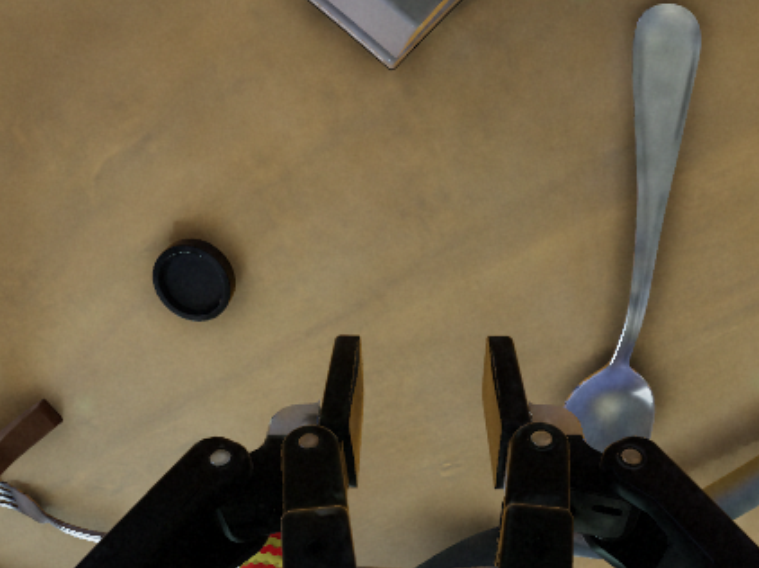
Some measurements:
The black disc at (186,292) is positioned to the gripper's left.
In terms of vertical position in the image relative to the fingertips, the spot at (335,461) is further down.
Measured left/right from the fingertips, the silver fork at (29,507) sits 23.5 centimeters left.
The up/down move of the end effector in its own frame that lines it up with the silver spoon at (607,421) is 6.0 centimeters down.
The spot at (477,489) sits 11.6 centimeters from the gripper's fingertips.
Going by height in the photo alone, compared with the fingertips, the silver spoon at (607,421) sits lower.
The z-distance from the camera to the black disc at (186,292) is 19.7 centimeters.
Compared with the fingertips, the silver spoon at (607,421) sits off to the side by 7.6 centimeters right.
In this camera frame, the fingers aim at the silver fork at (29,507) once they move down.
